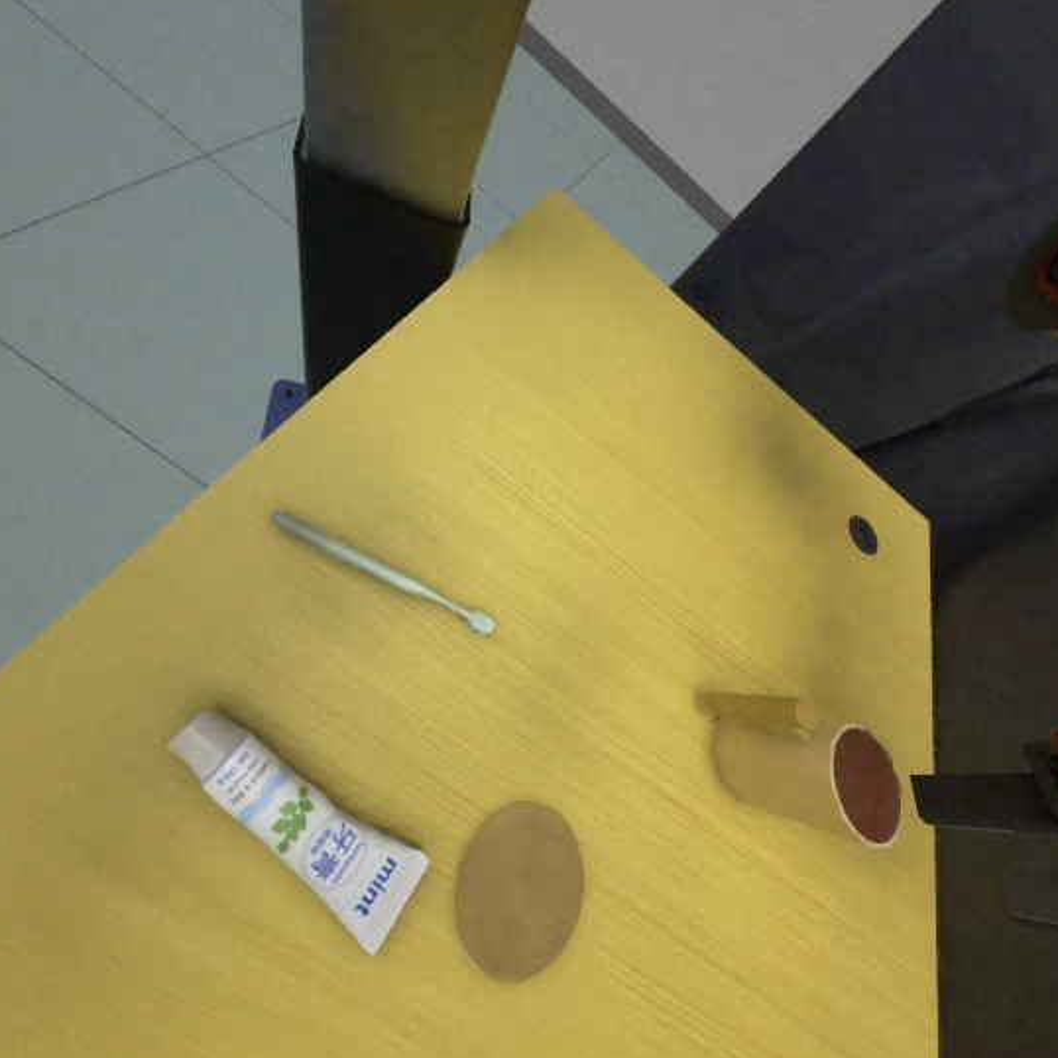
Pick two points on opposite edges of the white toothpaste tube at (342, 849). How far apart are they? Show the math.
Actual size ≈ 13.9 cm
Edges: (238, 745), (401, 908)
Size in pixels = √((401 − 238)² + (908 − 745)²) = 231 px
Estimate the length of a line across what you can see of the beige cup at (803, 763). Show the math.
Actual size ≈ 8.3 cm
Edges: (785, 817), (819, 720)
Size in pixels = √((819 − 785)² + (817 − 720)²) = 103 px
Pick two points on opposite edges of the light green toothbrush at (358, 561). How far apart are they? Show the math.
Actual size ≈ 18.3 cm
Edges: (271, 516), (491, 629)
Size in pixels = √((491 − 271)² + (629 − 516)²) = 247 px
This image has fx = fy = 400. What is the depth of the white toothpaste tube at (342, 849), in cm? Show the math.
Depth = focal length × actual size ÷ size in pixels = 400 × 13.9 ÷ 231 = 24.1 cm
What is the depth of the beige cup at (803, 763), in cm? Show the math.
Depth = focal length × actual size ÷ size in pixels = 400 × 8.3 ÷ 103 = 32.2 cm
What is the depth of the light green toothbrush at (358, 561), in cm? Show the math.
Depth = focal length × actual size ÷ size in pixels = 400 × 18.3 ÷ 247 = 29.6 cm
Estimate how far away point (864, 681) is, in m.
0.480
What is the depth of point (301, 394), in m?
1.083
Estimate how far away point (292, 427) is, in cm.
32.4
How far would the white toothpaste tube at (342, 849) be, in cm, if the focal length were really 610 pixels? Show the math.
Depth = focal length × actual size ÷ size in pixels = 610 × 13.9 ÷ 231 = 36.7 cm
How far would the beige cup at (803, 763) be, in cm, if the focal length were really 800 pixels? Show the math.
Depth = focal length × actual size ÷ size in pixels = 800 × 8.3 ÷ 103 = 64.5 cm
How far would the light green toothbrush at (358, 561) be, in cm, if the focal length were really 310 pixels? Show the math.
Depth = focal length × actual size ÷ size in pixels = 310 × 18.3 ÷ 247 = 23.0 cm
